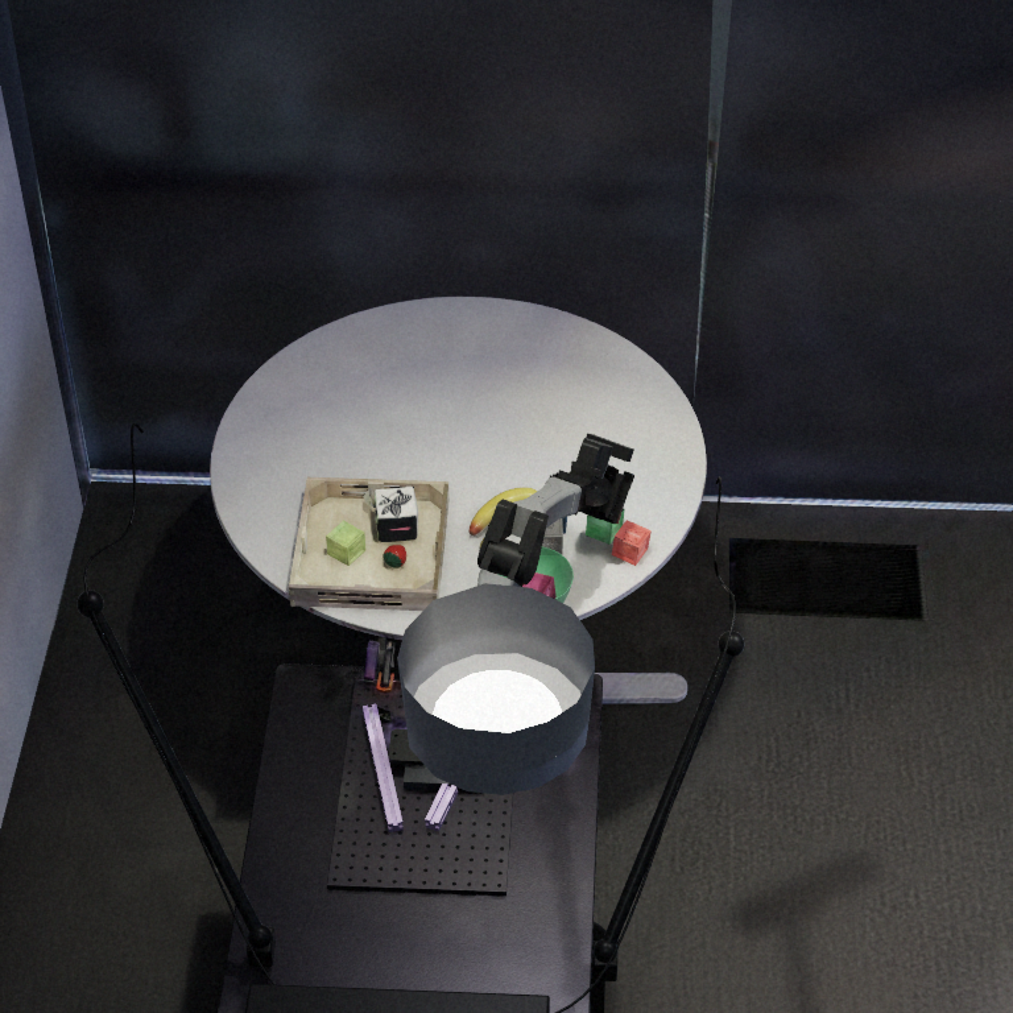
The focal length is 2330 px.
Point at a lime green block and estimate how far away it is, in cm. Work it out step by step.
Location: (346, 546)
Opposite edges: (332, 556), (359, 529)
Size in the image = √((359 - 332)² + (556 - 529)²) = 38 px
Real size ≈ 7.7 cm
Depth = focal length · real size / size in the image = 2330 · 7.7 / 38 = 472.1 cm
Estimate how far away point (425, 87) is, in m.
4.867
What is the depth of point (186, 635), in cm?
536.5
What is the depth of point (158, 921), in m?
4.804
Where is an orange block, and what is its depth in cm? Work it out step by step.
Location: (627, 542)
Opposite edges: (622, 560), (639, 525)
Size in the image = √((639 - 622)² + (560 - 525)²) = 39 px
Real size ≈ 7.5 cm
Depth = focal length · real size / size in the image = 2330 · 7.5 / 39 = 448.1 cm
